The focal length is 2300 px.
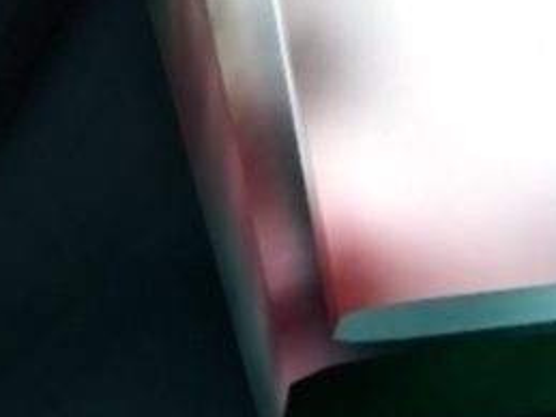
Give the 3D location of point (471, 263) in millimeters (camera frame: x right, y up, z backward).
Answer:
(22, -6, -259)

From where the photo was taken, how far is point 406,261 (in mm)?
258

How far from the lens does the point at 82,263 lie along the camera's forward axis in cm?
31.4

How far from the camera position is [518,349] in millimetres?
277

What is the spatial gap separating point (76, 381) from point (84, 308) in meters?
0.012

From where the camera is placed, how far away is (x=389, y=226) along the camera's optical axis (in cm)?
26.0

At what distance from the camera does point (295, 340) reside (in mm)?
274

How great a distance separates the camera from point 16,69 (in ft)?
1.089

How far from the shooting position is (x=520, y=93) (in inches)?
10.67

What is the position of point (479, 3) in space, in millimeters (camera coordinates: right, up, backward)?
(24, 25, -276)

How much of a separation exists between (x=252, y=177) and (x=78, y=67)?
6.5 centimetres

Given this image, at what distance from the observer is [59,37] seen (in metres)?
0.344

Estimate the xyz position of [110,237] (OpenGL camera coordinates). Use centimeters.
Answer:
(-2.3, -0.4, -31.7)

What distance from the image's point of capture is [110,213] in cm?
32.0
